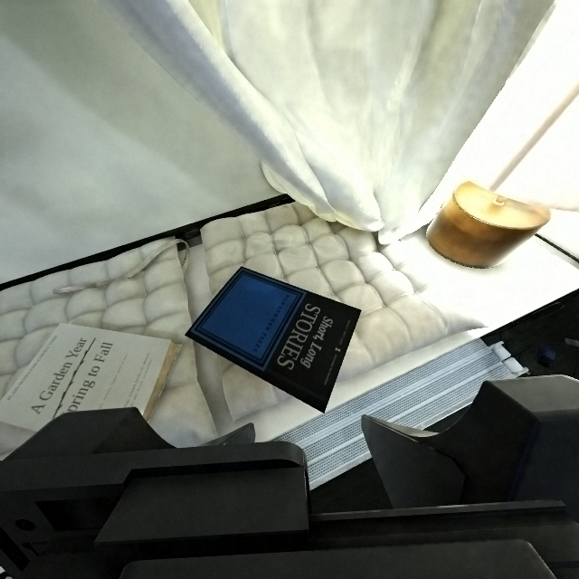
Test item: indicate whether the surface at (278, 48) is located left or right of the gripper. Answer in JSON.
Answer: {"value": "left"}
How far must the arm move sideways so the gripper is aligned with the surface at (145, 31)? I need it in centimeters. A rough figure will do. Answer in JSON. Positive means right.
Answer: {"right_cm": -10}
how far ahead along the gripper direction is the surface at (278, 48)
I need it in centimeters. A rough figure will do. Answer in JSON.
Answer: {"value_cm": 13}
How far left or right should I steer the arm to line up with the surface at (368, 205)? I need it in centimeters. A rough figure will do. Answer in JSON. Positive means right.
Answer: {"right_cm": 11}
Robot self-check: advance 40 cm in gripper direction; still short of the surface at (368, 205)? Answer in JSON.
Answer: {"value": false}
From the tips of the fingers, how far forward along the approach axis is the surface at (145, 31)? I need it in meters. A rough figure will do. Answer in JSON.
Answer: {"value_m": 0.06}
